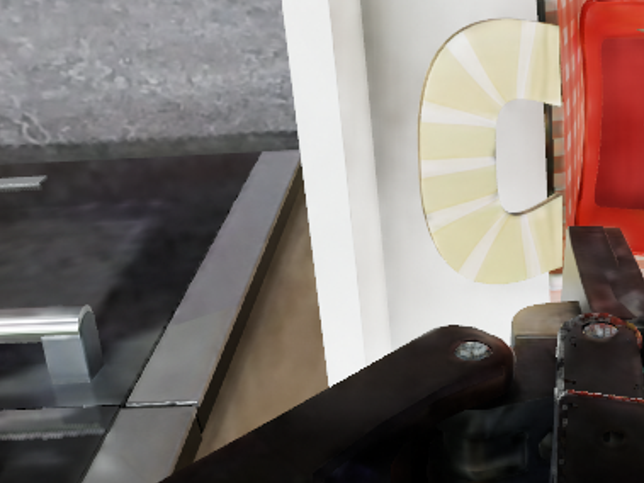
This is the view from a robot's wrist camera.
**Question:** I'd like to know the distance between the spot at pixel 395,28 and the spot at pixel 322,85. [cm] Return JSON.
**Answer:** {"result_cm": 9.5}

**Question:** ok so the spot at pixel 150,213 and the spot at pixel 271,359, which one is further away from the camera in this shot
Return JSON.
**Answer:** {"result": "spot at pixel 150,213"}

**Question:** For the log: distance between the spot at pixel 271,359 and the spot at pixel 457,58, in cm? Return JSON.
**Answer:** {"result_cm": 43.0}

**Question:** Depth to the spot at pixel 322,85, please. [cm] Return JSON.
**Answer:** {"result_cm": 26.5}

